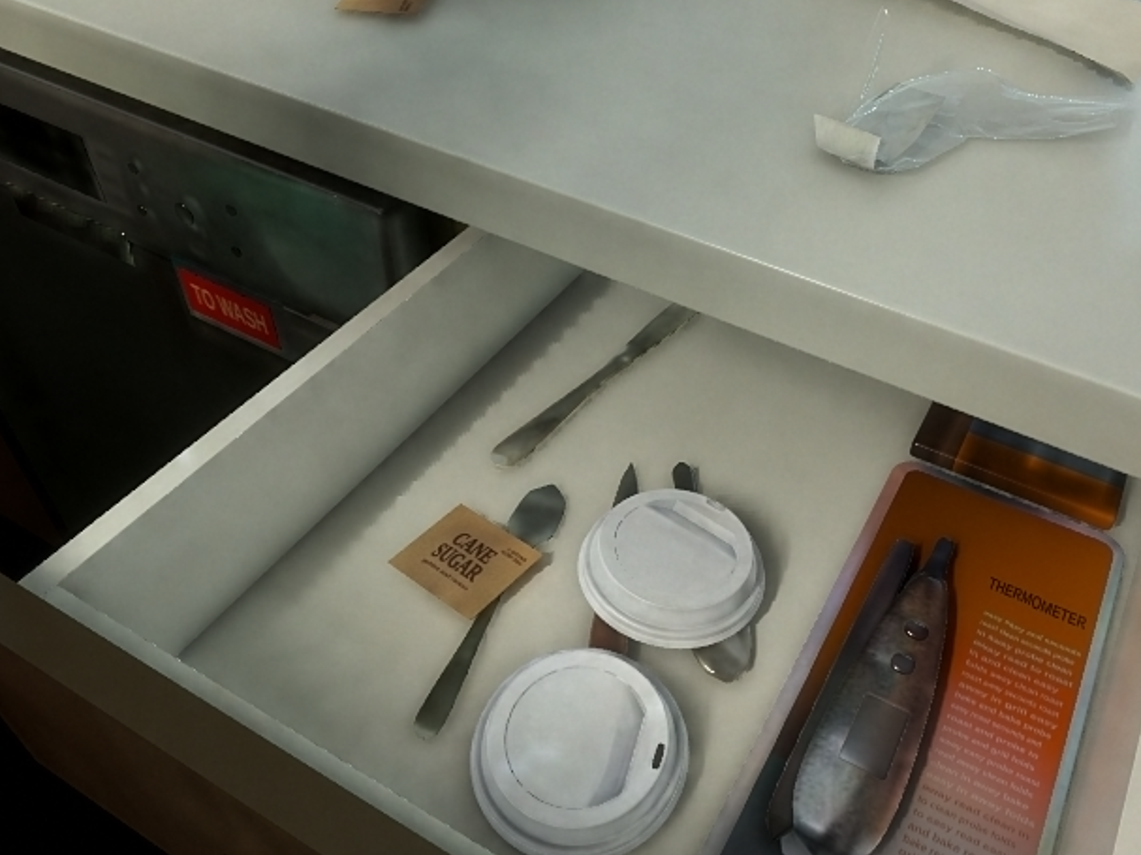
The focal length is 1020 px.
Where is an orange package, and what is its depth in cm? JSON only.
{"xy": [987, 598], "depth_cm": 50.5}
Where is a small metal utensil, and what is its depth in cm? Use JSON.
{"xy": [444, 698], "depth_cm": 45.6}
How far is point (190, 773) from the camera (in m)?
0.322
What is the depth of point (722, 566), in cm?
48.8
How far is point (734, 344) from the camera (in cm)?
64.5
